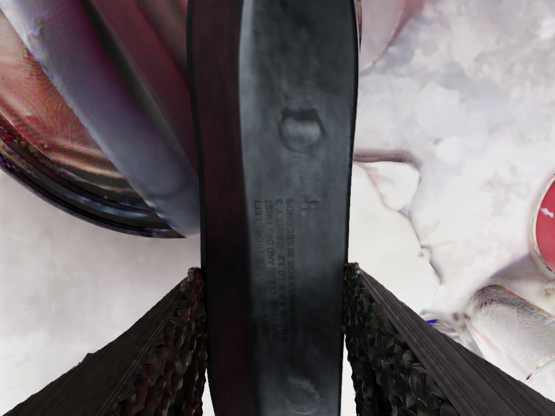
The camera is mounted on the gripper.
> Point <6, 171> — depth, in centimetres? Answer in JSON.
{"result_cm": 14.9}
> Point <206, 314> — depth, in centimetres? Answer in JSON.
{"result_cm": 9.1}
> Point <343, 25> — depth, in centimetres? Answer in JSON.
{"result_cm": 7.5}
